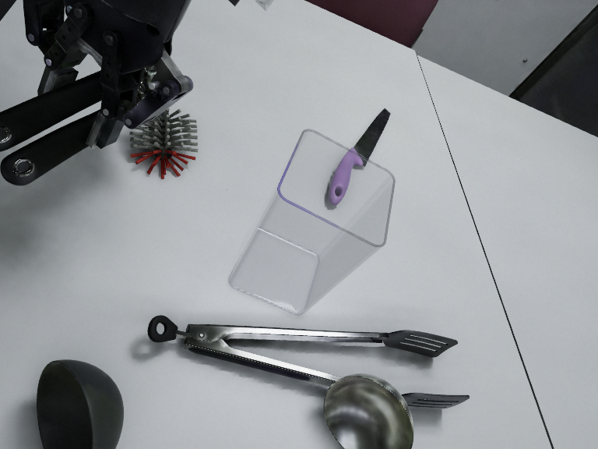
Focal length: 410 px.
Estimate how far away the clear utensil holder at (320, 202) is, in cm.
44.3
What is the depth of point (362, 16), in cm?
151.0
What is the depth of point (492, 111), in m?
1.05
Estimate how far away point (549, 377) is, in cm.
59.2
